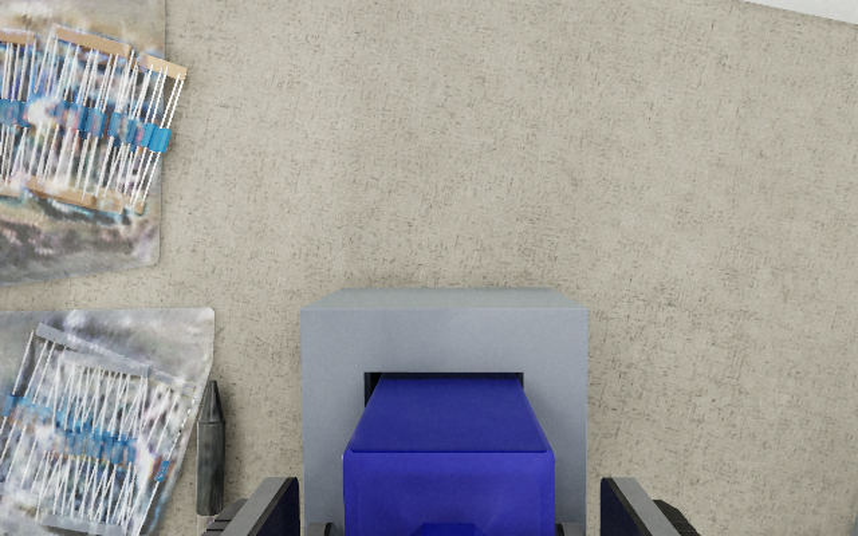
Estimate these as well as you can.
> Find which of the spot at <855, 97> and the pen near <215, 465> is closer to the robot's fingertips.
the pen near <215, 465>
> What offset, measured in the gripper's frame, separates the fingertips from the spot at <491, 271>?
right by 18 millimeters, up by 51 millimeters, forward by 122 millimeters
> Follow the gripper's pointing line: does it get within 40 millimeters of the spot at <278, 456>? Answer yes or no.
no
> What's the along-axis gap between the gripper tips and the spot at <278, 456>?
approximately 122 millimeters
